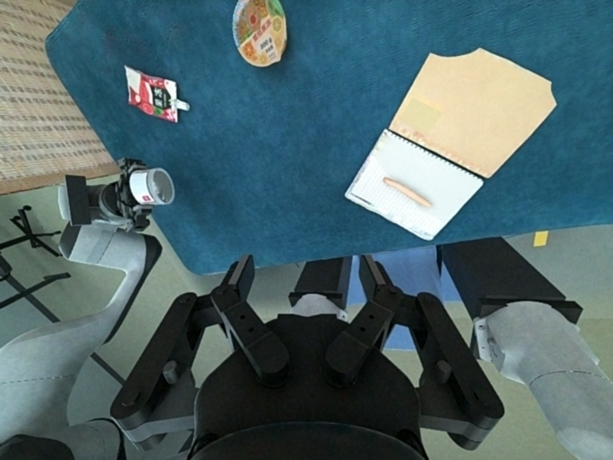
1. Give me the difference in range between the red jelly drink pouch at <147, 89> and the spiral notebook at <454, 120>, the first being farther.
I'd say 9.4 cm.
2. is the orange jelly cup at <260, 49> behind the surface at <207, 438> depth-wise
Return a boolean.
True
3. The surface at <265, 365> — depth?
Somewhere near 7.6 cm.
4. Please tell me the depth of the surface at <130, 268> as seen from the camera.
I'd estimate 49.8 cm.
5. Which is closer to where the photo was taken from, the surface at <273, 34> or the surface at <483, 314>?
Pretty sure it's the surface at <273, 34>.
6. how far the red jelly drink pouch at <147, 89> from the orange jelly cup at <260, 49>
Around 29.3 cm.
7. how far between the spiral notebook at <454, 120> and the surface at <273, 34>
About 32.8 cm, straight-line.
